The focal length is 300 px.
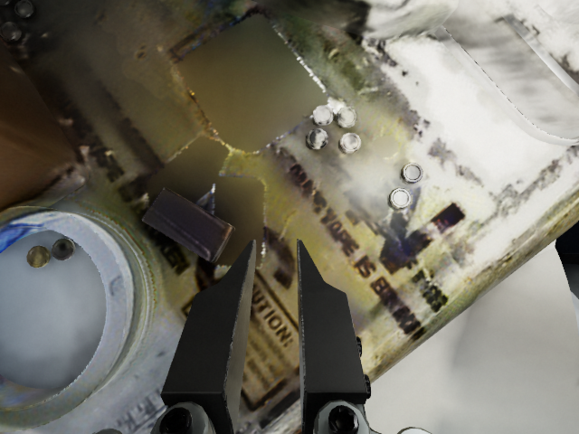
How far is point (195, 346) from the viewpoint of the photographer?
67mm

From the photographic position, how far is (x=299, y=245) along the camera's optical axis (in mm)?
106

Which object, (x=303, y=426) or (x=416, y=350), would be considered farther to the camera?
(x=416, y=350)

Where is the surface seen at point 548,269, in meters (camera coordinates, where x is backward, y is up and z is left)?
(-0.201, -0.036, -0.174)

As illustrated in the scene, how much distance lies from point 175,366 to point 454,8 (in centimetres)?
17.8

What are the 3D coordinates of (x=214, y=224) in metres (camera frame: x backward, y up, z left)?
(-0.136, -0.004, 0.034)

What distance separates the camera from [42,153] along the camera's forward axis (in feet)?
0.392

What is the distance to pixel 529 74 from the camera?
0.129 m

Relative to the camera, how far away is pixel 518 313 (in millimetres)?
203

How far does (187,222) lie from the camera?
0.445 ft

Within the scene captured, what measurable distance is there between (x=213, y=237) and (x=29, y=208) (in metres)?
0.077

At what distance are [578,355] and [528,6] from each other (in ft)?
0.738

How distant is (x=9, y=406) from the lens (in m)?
0.118

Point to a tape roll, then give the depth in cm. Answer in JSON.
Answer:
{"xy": [110, 350], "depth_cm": 11.9}

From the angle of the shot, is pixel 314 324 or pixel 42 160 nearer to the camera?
pixel 314 324

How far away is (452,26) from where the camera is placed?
0.474 feet

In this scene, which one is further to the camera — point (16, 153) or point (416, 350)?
point (416, 350)

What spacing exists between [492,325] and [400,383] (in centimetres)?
7.5

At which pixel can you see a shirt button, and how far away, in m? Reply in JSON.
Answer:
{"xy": [398, 196], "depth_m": 0.142}
